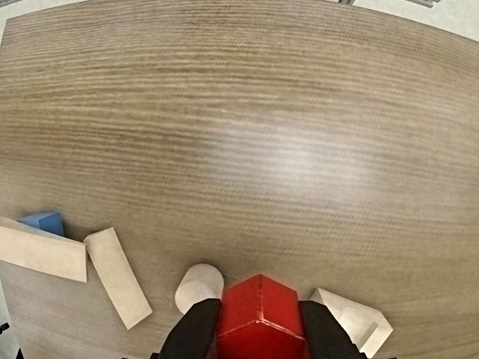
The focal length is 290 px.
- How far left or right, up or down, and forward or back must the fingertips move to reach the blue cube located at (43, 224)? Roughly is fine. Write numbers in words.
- left sixteen centimetres, up three centimetres and forward five centimetres
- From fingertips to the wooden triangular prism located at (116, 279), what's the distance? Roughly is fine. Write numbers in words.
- twelve centimetres
